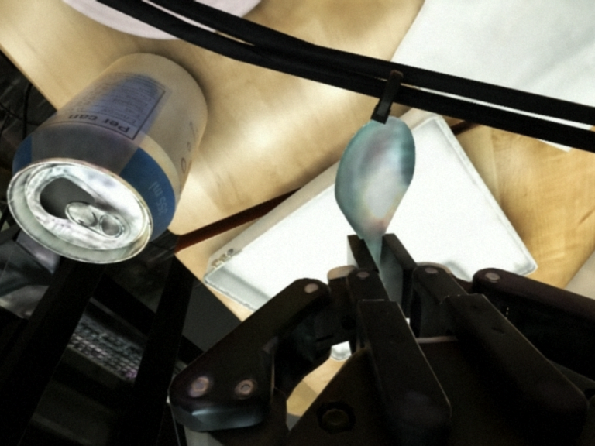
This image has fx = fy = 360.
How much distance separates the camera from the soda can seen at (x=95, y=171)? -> 5.4 inches
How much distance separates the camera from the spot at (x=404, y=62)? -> 9.0 inches
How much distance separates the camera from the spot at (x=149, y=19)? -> 3.6 inches
